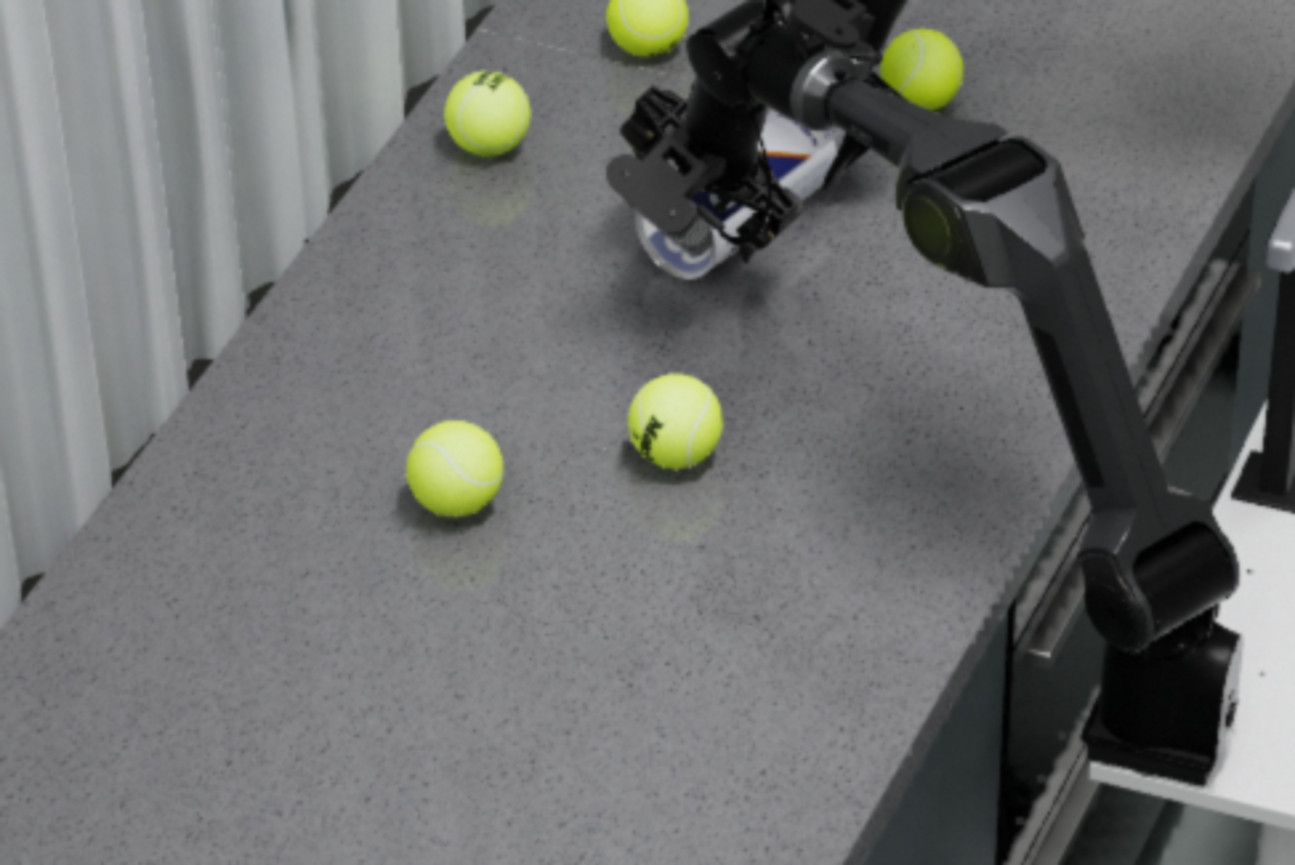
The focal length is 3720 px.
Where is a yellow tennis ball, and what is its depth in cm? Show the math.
Position in the image: (644, 9)
Edge pixels: (606, 15), (688, 15)
Size in pixels = 688 - 606 = 82 px
Physical size ≈ 6.7 cm
Depth = focal length × physical size / size in pixels = 3720 × 6.7 / 82 = 304.0 cm
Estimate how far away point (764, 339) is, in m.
2.788
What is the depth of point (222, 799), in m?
2.379
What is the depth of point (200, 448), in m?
2.658
